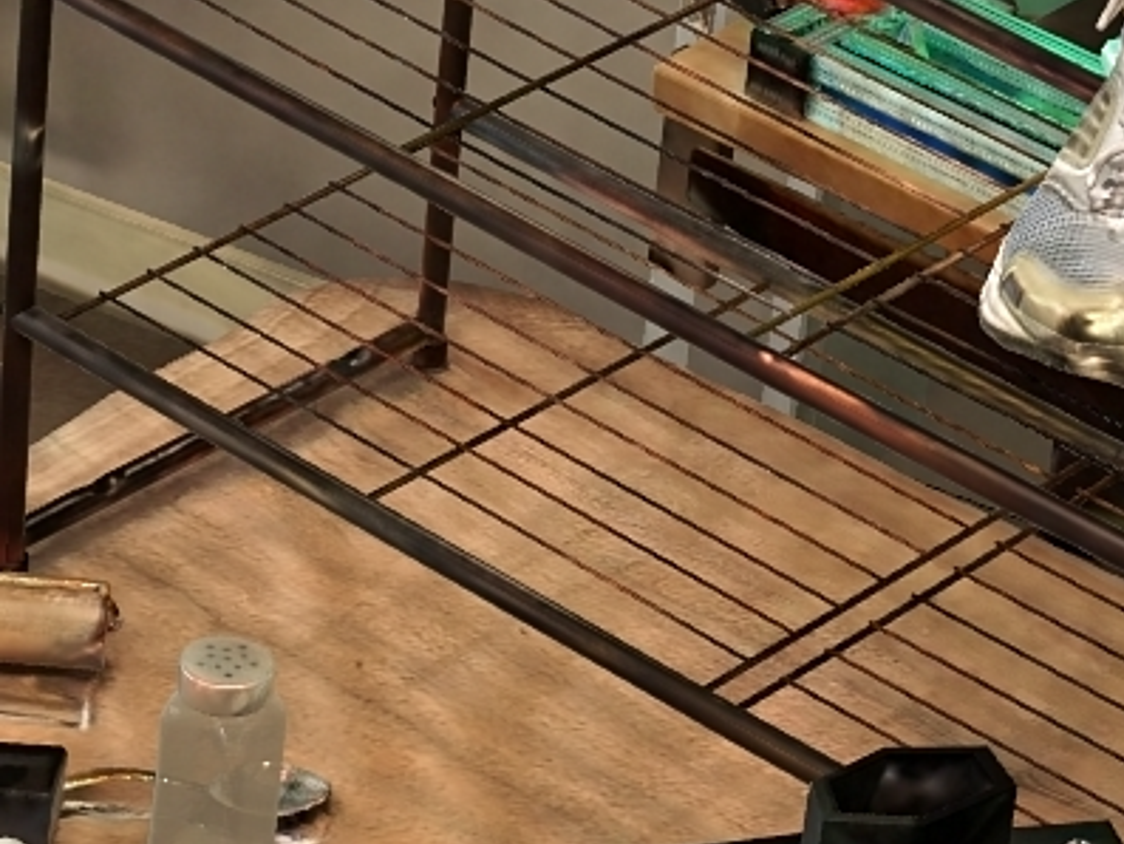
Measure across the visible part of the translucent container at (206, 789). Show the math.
Real size ~ 5.4 cm
Opposite edges: (156, 785), (280, 797)
Size in the image = sqrt((280 - 156)**2 + (797 - 785)**2) = 125 px
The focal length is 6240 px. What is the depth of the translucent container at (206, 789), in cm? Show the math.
Depth = focal length * real size / size in the image = 6240 * 5.4 / 125 = 269.6 cm
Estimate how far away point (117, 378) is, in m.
2.729
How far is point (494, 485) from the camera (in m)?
2.956
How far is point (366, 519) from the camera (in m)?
2.657
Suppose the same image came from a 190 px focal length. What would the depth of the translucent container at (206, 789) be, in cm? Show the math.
Depth = focal length * real size / size in the image = 190 * 5.4 / 125 = 8.2 cm
